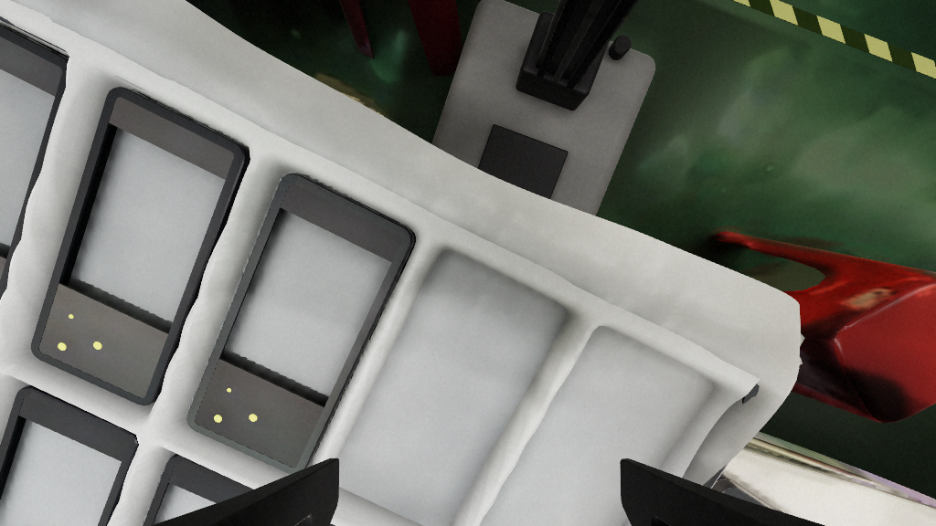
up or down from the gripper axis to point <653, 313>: up
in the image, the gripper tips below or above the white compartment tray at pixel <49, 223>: below
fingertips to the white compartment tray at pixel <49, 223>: 25 cm
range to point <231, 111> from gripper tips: 19 cm
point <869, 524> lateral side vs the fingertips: right
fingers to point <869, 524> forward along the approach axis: 12 cm
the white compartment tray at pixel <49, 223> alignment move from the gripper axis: left: 23 cm; up: 9 cm
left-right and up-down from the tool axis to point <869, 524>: right: 29 cm; down: 12 cm
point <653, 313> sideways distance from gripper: right: 9 cm
